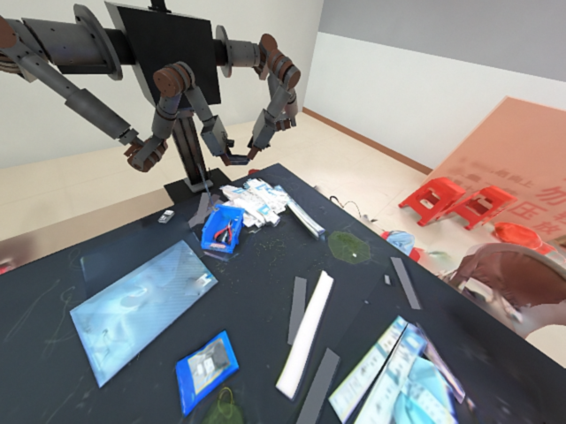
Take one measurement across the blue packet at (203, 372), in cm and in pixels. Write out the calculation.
Actual size ≈ 10.9 cm
Opposite edges: (187, 355), (216, 386)
Size in pixels = √((216 - 187)² + (386 - 355)²) = 42 px
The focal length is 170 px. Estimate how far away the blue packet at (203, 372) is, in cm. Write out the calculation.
Distance from the camera = focal length × actual size / size in pixels = 170 × 10.9 / 42 = 44.1 cm
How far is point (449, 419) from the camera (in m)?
0.400
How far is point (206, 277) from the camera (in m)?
0.576
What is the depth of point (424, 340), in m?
0.535
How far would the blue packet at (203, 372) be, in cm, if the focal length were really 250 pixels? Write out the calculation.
Distance from the camera = focal length × actual size / size in pixels = 250 × 10.9 / 42 = 64.9 cm
